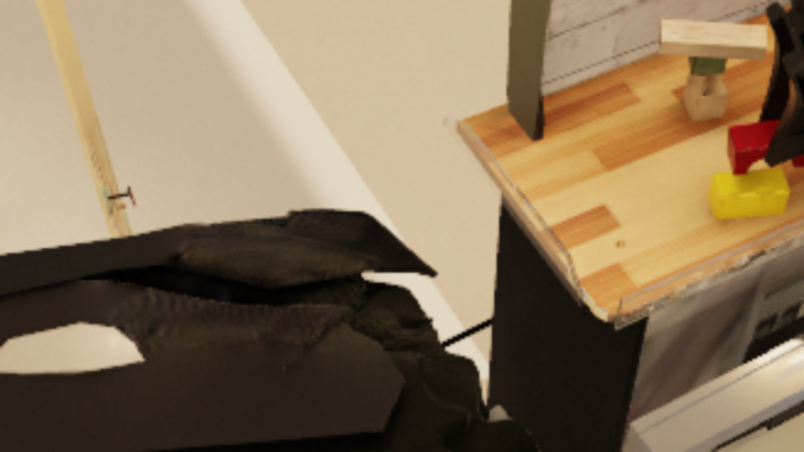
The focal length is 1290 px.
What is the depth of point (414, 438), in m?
0.961
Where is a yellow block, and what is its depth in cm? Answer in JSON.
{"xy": [741, 200], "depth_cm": 107.9}
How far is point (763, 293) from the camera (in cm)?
115.3
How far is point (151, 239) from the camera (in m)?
1.069
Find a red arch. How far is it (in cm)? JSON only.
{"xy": [743, 141], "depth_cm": 104.1}
